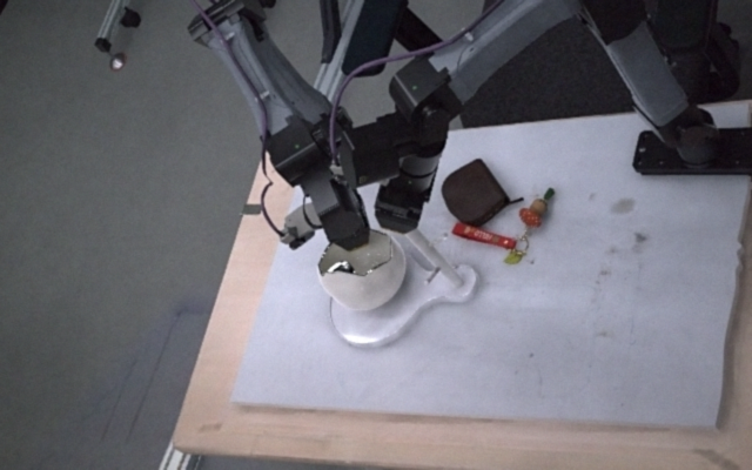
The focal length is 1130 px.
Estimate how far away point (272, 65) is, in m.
1.749
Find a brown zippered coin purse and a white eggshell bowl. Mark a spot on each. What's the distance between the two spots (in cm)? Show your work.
Brown zippered coin purse: pixel (477, 201), depth ≈ 177.9 cm
White eggshell bowl: pixel (354, 275), depth ≈ 170.2 cm
Offset across the image ≈ 22.4 cm
Depth offset = 177.9 - 170.2 = 7.7 cm
Distance = √(offset across the image² + depth offset²) = √(22.4² + 7.7²) = 23.7 cm
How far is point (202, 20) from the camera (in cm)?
162.6
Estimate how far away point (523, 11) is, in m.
1.307
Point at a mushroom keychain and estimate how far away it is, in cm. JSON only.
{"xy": [536, 213], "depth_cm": 171.7}
